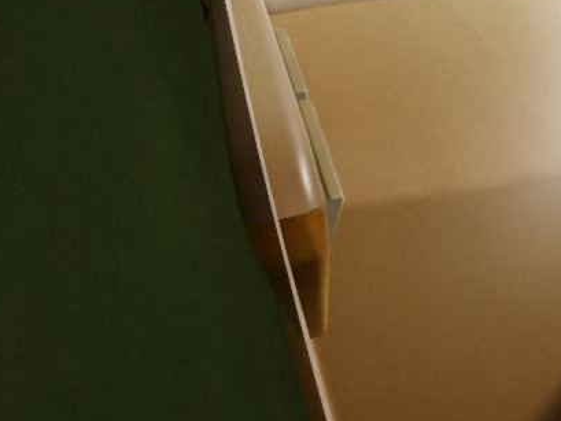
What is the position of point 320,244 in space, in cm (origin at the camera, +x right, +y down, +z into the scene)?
(0.5, 0.4, 4.5)

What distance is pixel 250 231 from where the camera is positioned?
1.68 inches

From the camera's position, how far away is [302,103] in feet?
0.263

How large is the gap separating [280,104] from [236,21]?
0.020m

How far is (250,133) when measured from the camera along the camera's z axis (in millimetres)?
43

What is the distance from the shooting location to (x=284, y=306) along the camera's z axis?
0.221 feet

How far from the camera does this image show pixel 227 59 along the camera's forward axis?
1.98 inches

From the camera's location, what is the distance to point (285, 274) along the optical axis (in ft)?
0.163

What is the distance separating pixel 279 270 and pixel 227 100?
22mm

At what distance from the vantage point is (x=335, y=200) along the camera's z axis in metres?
0.070

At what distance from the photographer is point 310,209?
0.134ft

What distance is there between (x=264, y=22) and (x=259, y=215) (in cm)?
3.2

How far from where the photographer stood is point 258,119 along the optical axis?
0.044 metres

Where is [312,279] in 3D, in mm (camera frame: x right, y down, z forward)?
(4, 10, 54)

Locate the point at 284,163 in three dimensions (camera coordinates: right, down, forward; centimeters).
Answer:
(0.0, -0.5, 4.1)
